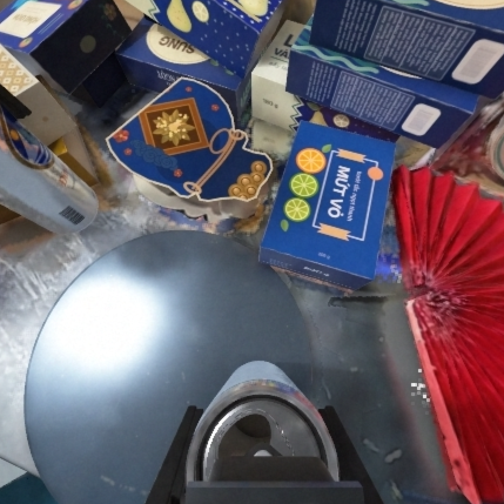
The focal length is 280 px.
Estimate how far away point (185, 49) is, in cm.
32.4
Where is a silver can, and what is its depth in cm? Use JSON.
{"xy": [5, 161], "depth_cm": 17.4}
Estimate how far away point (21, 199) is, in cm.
20.1
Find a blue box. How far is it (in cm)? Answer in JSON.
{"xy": [439, 115], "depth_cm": 22.6}
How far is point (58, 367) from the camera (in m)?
0.247
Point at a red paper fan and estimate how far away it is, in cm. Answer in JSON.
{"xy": [478, 261], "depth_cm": 27.1}
